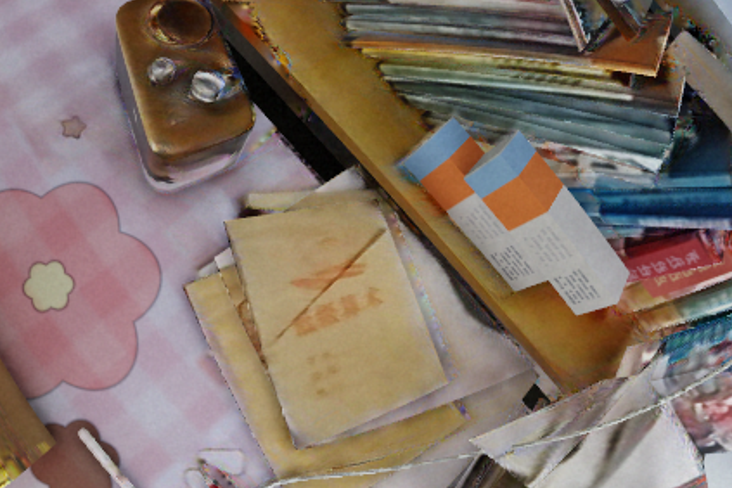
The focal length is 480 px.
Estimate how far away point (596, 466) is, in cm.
26.6
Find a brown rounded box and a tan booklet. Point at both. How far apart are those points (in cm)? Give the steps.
Brown rounded box: pixel (199, 85), depth ≈ 29.9 cm
Tan booklet: pixel (369, 346), depth ≈ 32.5 cm
Difference in the image plane ≈ 20.9 cm
Depth difference = 32.5 - 29.9 = 2.6 cm
Distance = √(difference in the image plane² + depth difference²) = √(20.9² + 2.6²) = 21.1 cm
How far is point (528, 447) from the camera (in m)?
0.26
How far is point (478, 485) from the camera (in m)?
0.32
